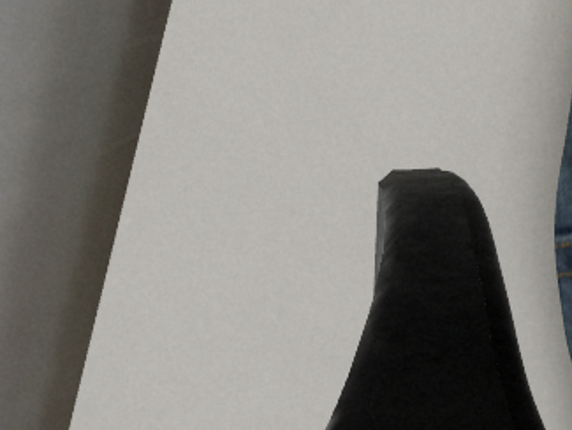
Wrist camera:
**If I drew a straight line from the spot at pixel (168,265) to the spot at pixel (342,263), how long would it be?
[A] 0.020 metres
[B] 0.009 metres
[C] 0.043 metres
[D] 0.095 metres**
[C]

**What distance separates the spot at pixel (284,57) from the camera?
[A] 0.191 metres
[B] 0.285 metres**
[B]

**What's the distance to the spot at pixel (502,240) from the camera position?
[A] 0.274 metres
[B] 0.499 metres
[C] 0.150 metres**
[A]

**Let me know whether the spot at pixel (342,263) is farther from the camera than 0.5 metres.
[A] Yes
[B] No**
[B]

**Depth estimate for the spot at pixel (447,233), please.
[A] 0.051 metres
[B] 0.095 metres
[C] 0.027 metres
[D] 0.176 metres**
[B]

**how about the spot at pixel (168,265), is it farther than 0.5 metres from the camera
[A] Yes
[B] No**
[B]

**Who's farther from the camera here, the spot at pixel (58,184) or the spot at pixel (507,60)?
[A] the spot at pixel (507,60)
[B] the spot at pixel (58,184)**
[B]

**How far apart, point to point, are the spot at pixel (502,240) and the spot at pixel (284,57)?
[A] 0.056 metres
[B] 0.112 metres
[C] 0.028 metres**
[A]

